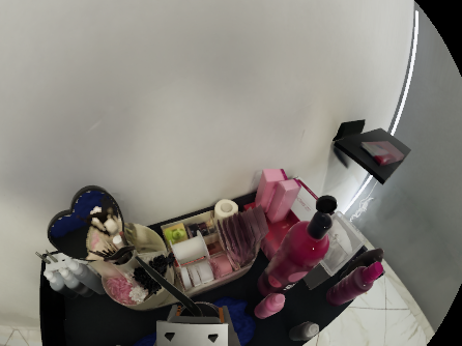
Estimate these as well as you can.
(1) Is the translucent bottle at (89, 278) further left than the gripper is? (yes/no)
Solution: Yes.
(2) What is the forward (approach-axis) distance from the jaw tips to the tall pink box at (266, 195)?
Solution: Approx. 10.1 in.
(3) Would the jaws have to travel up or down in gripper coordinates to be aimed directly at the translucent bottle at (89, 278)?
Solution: Down.
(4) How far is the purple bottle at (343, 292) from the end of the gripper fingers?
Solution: Approx. 12.2 in.
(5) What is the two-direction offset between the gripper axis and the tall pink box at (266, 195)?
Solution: 5.3 in to the right / 3.5 in up.
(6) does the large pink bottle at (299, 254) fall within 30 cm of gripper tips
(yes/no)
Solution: Yes.
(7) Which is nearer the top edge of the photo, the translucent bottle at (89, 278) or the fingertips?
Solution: The translucent bottle at (89, 278).
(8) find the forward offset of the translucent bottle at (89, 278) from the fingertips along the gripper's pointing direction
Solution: Approx. 5.7 in.
